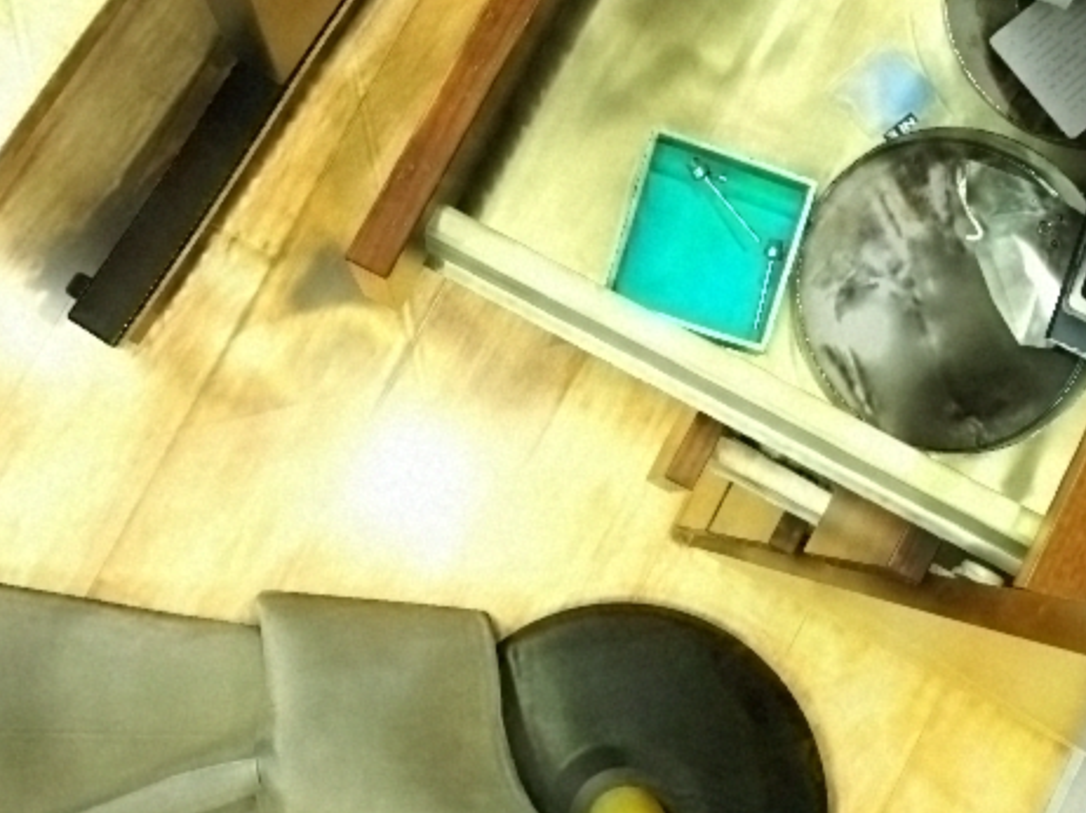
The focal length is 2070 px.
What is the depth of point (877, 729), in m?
1.786
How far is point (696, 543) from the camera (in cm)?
173.3
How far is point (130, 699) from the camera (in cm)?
168.9
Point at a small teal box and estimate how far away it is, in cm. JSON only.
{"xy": [666, 229], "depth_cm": 82.7}
